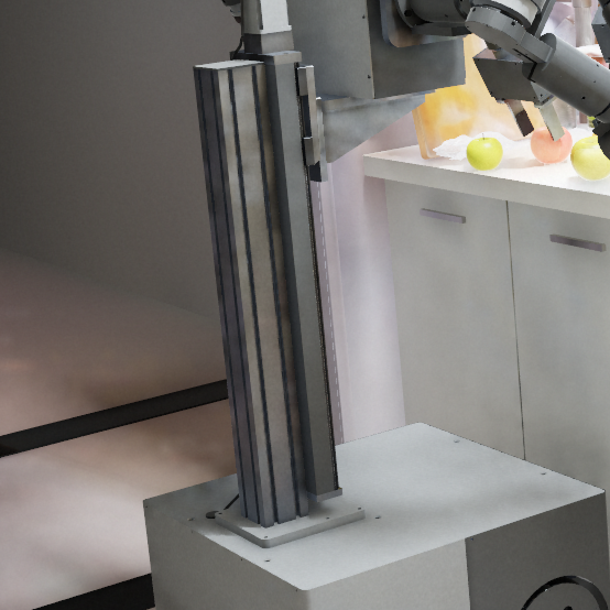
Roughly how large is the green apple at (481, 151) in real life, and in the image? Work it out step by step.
Real size ≈ 6.6 cm
Opposite edges: (466, 151), (503, 151)
Size in the image = 503 − 466 = 37 px
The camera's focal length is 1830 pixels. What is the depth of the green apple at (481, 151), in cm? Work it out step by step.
Depth = focal length × real size ÷ size in the image = 1830 × 6.6 ÷ 37 = 326.4 cm
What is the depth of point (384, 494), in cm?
301.8
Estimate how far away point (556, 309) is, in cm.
320.6
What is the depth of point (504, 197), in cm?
319.4
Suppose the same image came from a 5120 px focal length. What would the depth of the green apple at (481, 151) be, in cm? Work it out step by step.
Depth = focal length × real size ÷ size in the image = 5120 × 6.6 ÷ 37 = 913.3 cm
